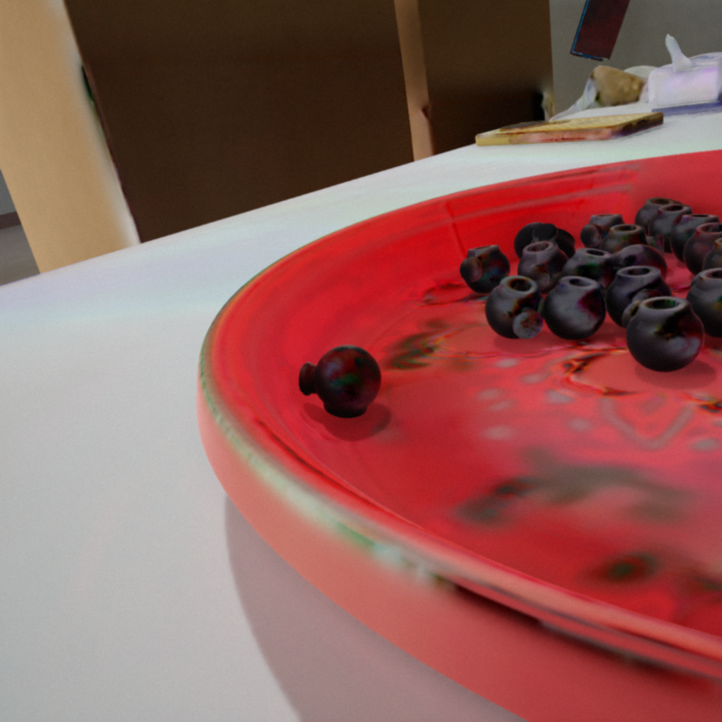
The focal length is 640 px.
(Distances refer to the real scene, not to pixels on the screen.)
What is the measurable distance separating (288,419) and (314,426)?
0.022 metres

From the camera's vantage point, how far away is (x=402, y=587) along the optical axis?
0.066 m

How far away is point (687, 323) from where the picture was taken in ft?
0.470

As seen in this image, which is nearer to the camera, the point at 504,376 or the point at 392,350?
the point at 504,376

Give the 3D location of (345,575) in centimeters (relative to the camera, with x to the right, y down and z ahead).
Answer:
(-0.2, 2.4, 7.2)

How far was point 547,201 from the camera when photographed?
0.856 feet

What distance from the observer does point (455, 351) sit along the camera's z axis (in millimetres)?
184

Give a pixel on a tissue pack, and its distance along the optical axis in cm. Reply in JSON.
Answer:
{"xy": [702, 91], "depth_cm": 60.2}

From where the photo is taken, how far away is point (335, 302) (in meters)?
0.207

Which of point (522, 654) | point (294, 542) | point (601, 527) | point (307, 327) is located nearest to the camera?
point (522, 654)

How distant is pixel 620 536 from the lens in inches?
4.12

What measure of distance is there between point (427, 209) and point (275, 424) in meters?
0.160

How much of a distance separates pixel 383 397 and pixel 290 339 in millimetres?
31

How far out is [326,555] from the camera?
0.245 feet

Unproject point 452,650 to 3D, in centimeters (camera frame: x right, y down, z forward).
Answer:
(0.9, 2.8, 6.2)

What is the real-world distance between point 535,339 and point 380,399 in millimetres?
49

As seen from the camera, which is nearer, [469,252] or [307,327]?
[307,327]

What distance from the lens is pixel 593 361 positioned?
0.533 ft
